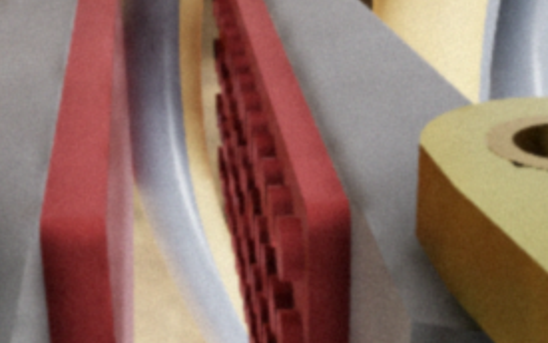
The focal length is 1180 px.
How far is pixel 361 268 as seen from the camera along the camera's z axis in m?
0.051

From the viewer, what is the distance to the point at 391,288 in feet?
0.146

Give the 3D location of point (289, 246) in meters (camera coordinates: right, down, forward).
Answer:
(0.001, 0.003, 0.055)

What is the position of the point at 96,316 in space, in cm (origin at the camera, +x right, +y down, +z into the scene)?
(-0.8, 0.7, 5.3)

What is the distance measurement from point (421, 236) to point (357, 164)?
0.011m

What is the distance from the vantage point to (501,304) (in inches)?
1.49

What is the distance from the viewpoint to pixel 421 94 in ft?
0.212

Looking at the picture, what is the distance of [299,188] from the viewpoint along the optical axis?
5.5cm

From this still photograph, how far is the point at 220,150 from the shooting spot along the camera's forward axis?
10.8 cm

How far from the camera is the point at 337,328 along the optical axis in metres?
0.055

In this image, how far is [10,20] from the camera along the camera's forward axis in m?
0.082

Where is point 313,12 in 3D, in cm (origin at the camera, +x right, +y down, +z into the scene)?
(0.3, -1.1, 8.2)

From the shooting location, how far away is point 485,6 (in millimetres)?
116
